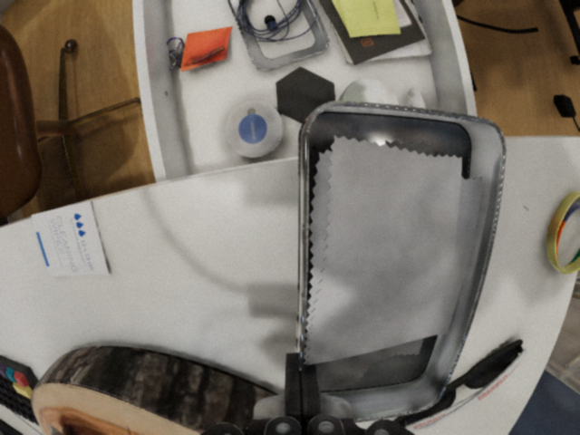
What is the two-direction offset between the gripper axis and the cleaning wipes packet, in cm? Answer: Left: 18.3 cm, up: 5.0 cm.
In the photo, does the dark grey folder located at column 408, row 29 appear to the left of the hand? (yes/no) Answer: No.
Please state the horizontal and vertical adjustment that aligns the gripper's axis with the black sunglasses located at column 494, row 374. In cm, please. Answer: Right: 19.9 cm, down: 10.2 cm.
Along the approach direction, how far must the gripper still advance to reach the black sunglasses, in cm? Answer: Approx. 5.3 cm.
